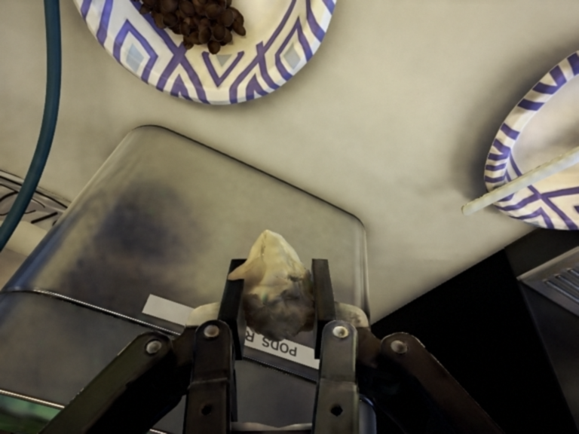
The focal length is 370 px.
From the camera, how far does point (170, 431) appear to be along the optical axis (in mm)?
172

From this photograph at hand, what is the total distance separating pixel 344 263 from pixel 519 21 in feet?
0.651

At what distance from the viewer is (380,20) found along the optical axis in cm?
23.4

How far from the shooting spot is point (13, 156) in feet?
1.143

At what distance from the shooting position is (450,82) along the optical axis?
25.6 centimetres

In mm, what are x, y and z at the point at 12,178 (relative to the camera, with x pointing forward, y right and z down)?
(365, -274, -38)

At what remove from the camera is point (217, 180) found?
0.957 ft

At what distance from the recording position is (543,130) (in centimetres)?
27.1

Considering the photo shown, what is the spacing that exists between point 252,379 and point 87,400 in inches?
4.52

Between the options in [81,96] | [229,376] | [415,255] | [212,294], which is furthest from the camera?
[415,255]

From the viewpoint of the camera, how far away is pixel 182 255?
23.4cm

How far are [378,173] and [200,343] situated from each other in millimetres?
236

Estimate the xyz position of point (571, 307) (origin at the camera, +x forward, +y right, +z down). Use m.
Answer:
(0.347, 0.264, 0.085)

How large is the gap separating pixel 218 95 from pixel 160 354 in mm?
176

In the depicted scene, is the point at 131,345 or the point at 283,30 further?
the point at 283,30

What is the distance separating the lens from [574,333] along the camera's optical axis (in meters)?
0.328

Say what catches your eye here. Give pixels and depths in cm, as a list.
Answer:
- coffee beans (200,13): 23.3 cm
- blue cable (54,15): 21.8 cm
- white plastic spoon (537,175): 25.8 cm

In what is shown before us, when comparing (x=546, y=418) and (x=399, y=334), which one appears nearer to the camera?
(x=399, y=334)
